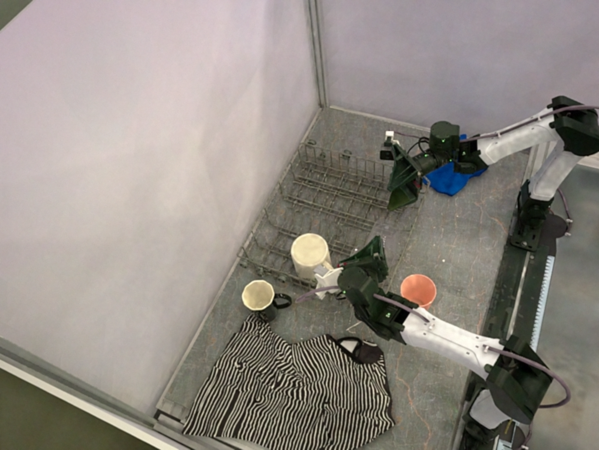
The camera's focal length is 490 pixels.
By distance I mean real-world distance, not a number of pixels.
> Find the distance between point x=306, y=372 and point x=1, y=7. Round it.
Around 3 feet
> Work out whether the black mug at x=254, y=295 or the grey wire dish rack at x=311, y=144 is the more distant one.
The grey wire dish rack
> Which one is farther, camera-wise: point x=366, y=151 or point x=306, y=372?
Point x=366, y=151
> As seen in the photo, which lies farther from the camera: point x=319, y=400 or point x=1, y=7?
Point x=319, y=400
